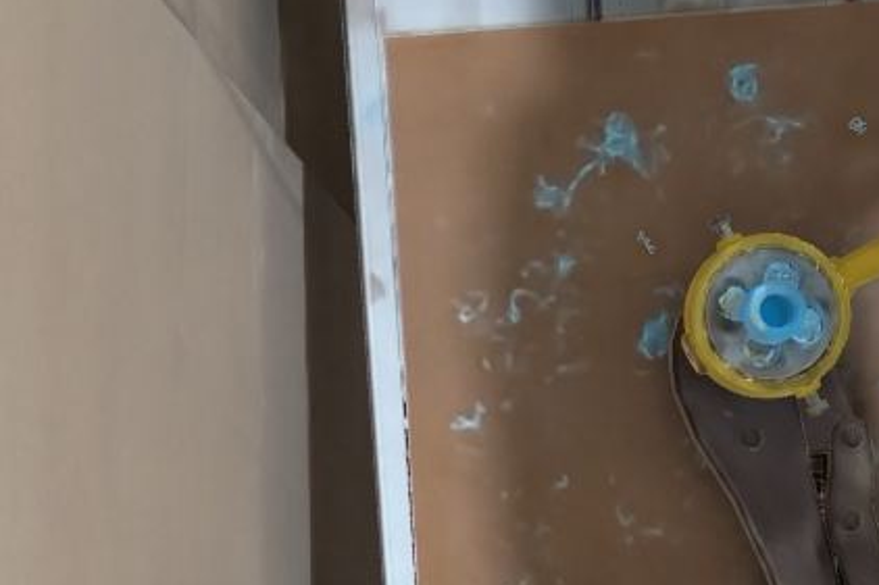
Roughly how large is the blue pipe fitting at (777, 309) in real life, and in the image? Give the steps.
Actual span ≈ 2.3 cm
Edges: (744, 326), (802, 297)
Apparent span = √((802 − 744)² + (326 − 297)²) = 65 px
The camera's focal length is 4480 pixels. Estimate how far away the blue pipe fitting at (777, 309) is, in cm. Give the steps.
Distance = focal length × actual span / apparent span = 4480 × 2.3 / 65 = 158.5 cm
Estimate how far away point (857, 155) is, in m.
1.669
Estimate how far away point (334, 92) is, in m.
1.969
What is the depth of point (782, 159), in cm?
167.0
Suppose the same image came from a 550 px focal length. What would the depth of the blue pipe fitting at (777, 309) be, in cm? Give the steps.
Distance = focal length × actual span / apparent span = 550 × 2.3 / 65 = 19.5 cm
